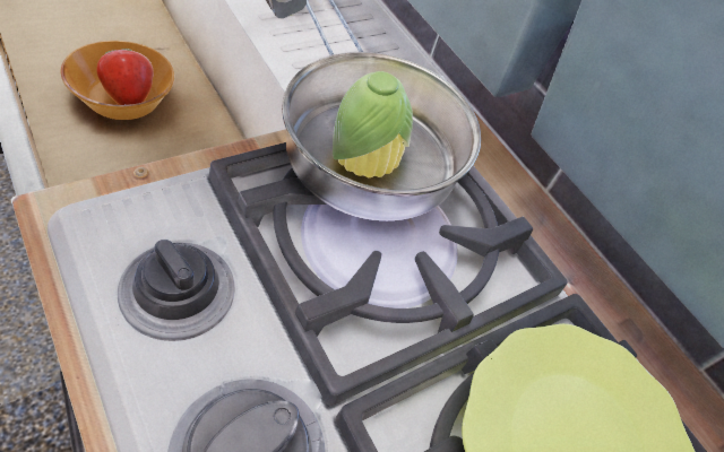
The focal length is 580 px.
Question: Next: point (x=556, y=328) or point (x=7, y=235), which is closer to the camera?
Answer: point (x=556, y=328)

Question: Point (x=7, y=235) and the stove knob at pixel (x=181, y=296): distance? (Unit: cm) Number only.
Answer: 75.7

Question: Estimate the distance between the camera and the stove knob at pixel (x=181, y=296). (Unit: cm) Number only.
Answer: 24.0

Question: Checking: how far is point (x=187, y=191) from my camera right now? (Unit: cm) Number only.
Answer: 29.0

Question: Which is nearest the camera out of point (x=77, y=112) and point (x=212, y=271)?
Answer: point (x=212, y=271)

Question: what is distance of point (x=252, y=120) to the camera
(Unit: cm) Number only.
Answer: 43.6

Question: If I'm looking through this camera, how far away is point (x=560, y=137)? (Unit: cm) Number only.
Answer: 29.1

